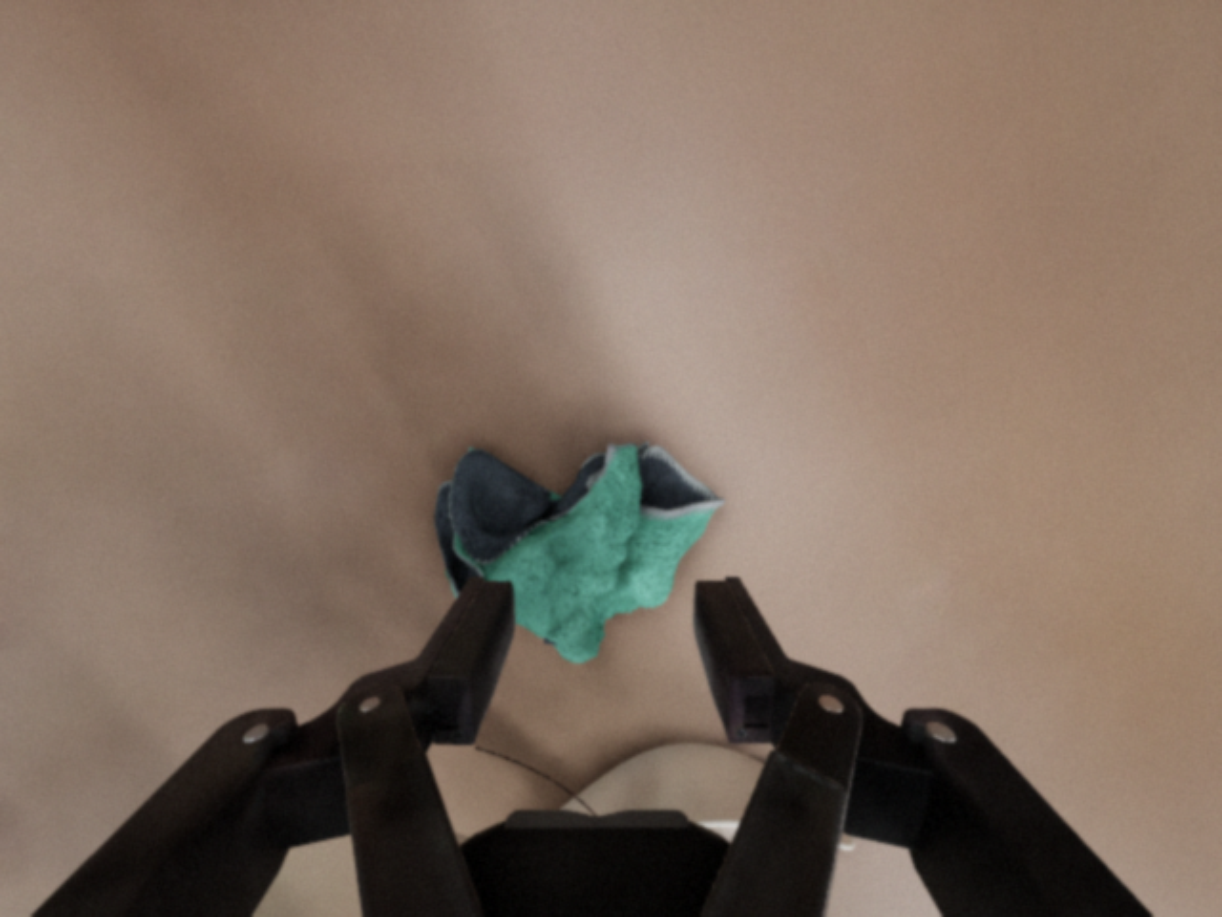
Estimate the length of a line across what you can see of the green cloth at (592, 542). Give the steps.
Actual size: about 13.9 cm
Edges: (458, 462), (671, 589)
Apparent size = sqrt((671 - 458)^2 + (589 - 462)^2) = 248 px
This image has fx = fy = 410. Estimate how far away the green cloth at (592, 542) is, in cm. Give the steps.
Distance = focal length * actual size / apparent size = 410 * 13.9 / 248 = 23.0 cm
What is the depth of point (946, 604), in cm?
25.5
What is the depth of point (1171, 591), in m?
0.253
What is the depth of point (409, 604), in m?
0.255
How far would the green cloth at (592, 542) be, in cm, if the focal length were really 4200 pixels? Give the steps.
Distance = focal length * actual size / apparent size = 4200 * 13.9 / 248 = 235.4 cm
